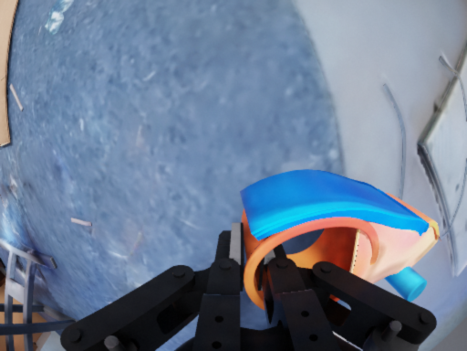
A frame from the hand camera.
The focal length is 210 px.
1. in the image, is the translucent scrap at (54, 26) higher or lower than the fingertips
The translucent scrap at (54, 26) is higher in the image.
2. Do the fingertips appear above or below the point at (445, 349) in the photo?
In the photo, the fingertips are above the point at (445, 349).
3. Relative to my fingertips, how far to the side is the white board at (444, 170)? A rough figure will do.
Maybe 13 inches to the right.
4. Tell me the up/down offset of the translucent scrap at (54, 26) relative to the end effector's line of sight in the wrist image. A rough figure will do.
Move 9 inches up.
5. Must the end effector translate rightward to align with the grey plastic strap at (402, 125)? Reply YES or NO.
YES.
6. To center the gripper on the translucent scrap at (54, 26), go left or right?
Left, judging by the image.
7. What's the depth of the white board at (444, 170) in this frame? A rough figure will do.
Depth: 8 inches.
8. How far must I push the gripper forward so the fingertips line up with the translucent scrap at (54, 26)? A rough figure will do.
The translucent scrap at (54, 26) is 4 inches ahead.
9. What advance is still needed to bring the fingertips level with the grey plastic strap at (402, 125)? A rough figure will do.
5 inches or so.
